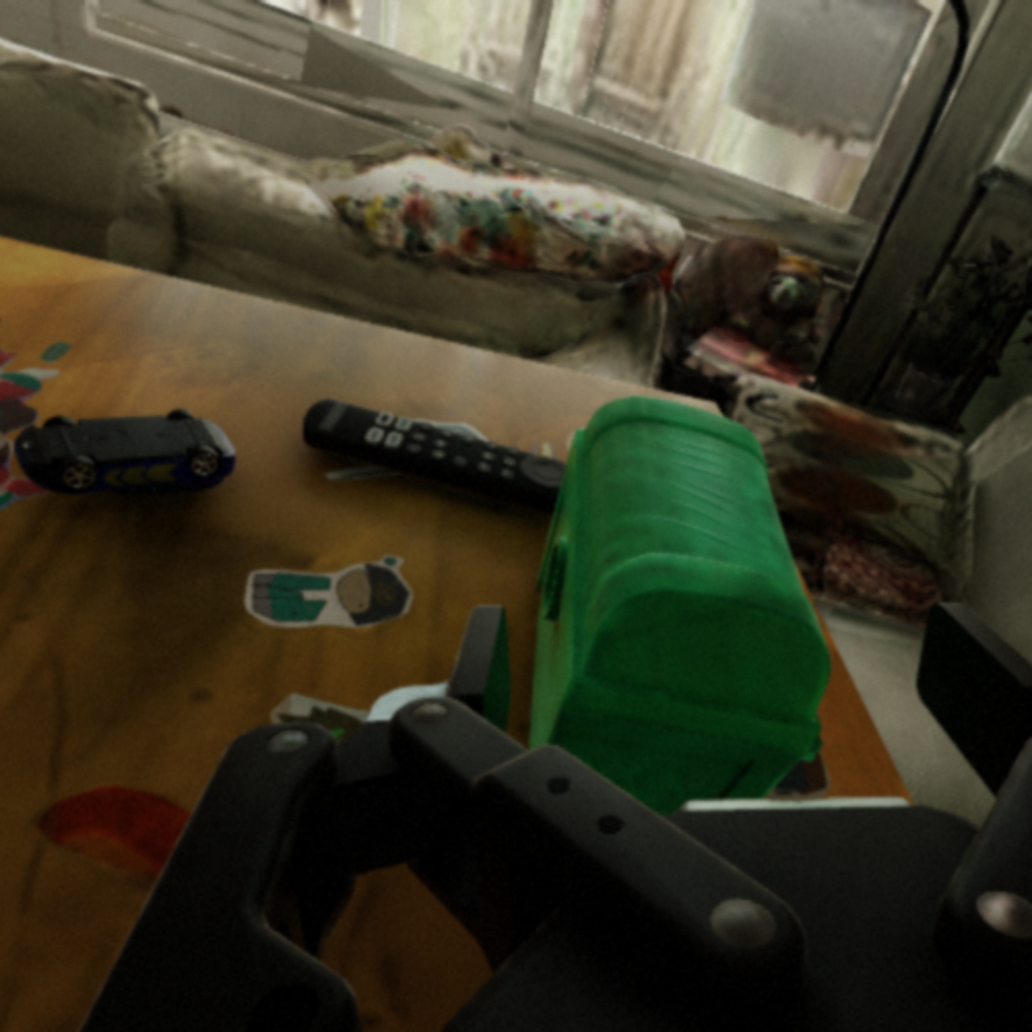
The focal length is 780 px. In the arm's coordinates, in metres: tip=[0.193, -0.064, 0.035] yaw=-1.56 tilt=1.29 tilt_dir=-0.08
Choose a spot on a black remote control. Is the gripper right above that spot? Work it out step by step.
Black remote control: at (372, 436)
Spot straight below the gripper: (564, 888)
Error right in the picture ≈ -0.100 m
Error up in the picture ≈ 0.203 m
Picture right, in the arm's axes = (cos(yaw), sin(yaw)) = (cos(-1.56), sin(-1.56)) = (0.011, -1.000)
Picture up, in the arm's axes = (-sin(yaw), cos(yaw)) = (1.000, 0.011)
Move = error right * picture right + error up * picture up = -0.100 * (0.011, -1.000) + 0.203 * (1.000, 0.011) = (0.202, 0.102) m
Target = tip + move = (0.193, -0.064) + (0.202, 0.102) = (0.395, 0.038) m
Length of the move = sqrt(0.202^2 + 0.102^2) = 0.226 m
Lined up (within 0.02 m)? 0.226 >= 0.02, so no
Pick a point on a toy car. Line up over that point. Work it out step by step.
Toy car: at (205, 446)
Spot straight below the gripper: (564, 888)
Error right in the picture ≈ -0.154 m
Error up in the picture ≈ 0.151 m
Picture right, in the arm's axes = (cos(yaw), sin(yaw)) = (cos(-1.56), sin(-1.56)) = (0.011, -1.000)
Picture up, in the arm's axes = (-sin(yaw), cos(yaw)) = (1.000, 0.011)
Move = error right * picture right + error up * picture up = -0.154 * (0.011, -1.000) + 0.151 * (1.000, 0.011) = (0.149, 0.156) m
Target = tip + move = (0.193, -0.064) + (0.149, 0.156) = (0.342, 0.092) m
Length of the move = sqrt(0.149^2 + 0.156^2) = 0.216 m
Lined up before moving (within 0.02 m)? 0.216 >= 0.02, so no
